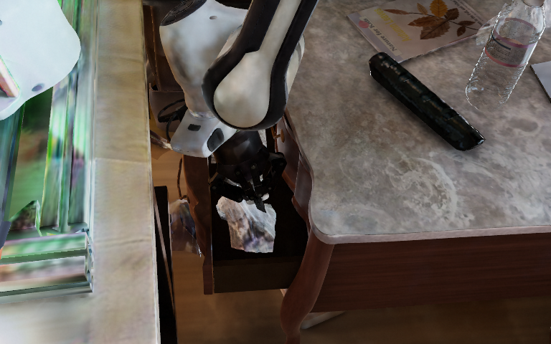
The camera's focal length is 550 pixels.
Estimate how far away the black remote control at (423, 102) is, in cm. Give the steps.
Physical span: about 4.6 cm
Endpoints: (414, 114), (433, 92)
Apparent span = sqrt((433 - 414)^2 + (114 - 92)^2) = 29 px
Depth = focal length * physical span / apparent span = 550 * 4.6 / 29 = 87.2 cm
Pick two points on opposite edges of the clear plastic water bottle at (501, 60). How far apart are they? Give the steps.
Physical span: about 17.7 cm
Endpoints: (477, 109), (530, 4)
Apparent span = sqrt((530 - 477)^2 + (109 - 4)^2) = 118 px
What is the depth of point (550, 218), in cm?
73.7
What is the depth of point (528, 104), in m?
0.875
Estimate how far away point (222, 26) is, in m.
0.673
